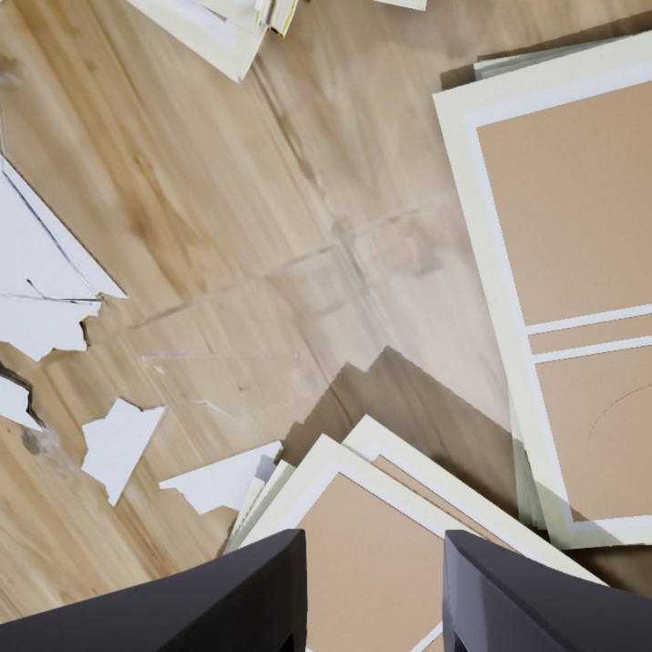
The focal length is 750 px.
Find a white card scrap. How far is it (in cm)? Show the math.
Position in the image: (126, 427)
Edges: (81, 425), (140, 456)
Size in pixels = sqrt((140 - 81)**2 + (456 - 425)**2) = 67 px
True size ~ 4.3 cm
Distance = focal length * true size / size in pixels = 750 * 4.3 / 67 = 48.1 cm
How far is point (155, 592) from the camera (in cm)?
5.6
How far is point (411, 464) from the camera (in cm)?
39.4
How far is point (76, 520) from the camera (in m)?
0.53
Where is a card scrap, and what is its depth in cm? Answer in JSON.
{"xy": [38, 316], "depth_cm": 45.3}
